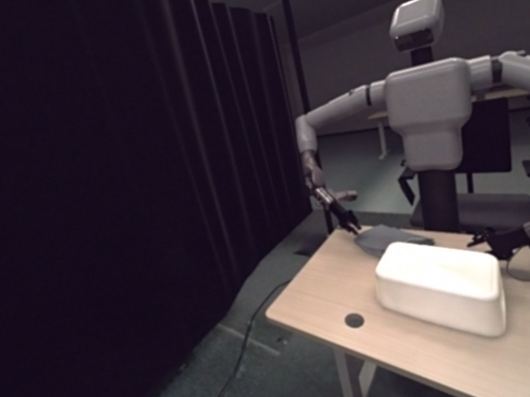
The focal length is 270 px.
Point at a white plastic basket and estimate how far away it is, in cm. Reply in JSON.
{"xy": [425, 282], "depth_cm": 65.5}
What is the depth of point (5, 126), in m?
0.941
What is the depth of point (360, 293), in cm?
80.1
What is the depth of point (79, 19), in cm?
116.1
